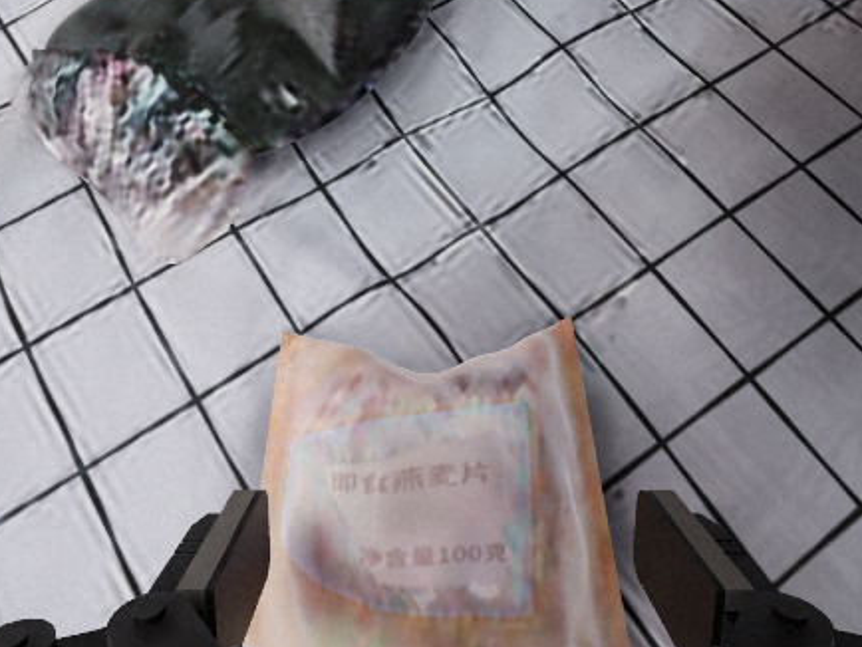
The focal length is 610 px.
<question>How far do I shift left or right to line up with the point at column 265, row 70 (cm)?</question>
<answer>Approximately 6.1 cm to the left.</answer>
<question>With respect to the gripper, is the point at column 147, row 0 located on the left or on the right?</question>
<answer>The point at column 147, row 0? left.</answer>
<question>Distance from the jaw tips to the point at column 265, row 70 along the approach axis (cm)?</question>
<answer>Close to 8.8 cm.</answer>
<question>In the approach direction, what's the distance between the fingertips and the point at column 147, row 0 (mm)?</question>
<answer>About 106 mm.</answer>
